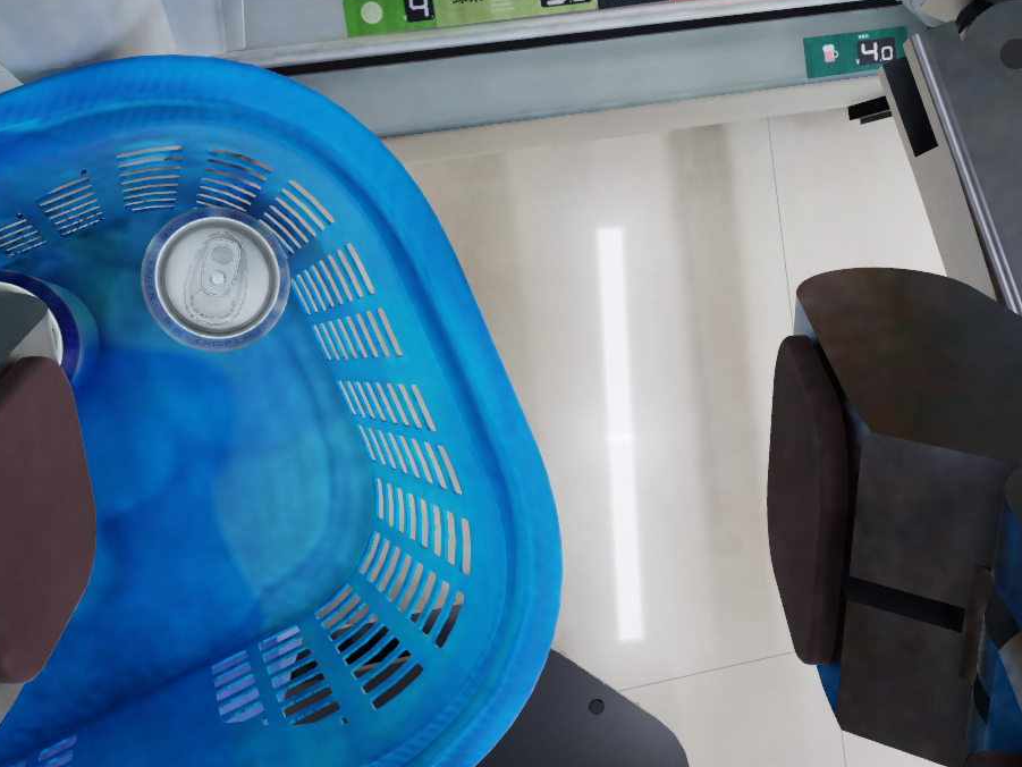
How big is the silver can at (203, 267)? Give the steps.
True span ≈ 6.5 cm
Edge pixels: (162, 227), (268, 332)
Span in the image = √((268 − 162)² + (332 − 227)²) = 149 px
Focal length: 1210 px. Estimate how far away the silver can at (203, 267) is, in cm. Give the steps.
Depth = focal length × true span ÷ span in the image = 1210 × 6.5 ÷ 149 = 52.8 cm
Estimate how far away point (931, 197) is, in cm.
22.7
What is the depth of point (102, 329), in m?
0.673
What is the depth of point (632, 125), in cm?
100.2
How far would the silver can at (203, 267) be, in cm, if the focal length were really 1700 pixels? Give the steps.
Depth = focal length × true span ÷ span in the image = 1700 × 6.5 ÷ 149 = 74.2 cm
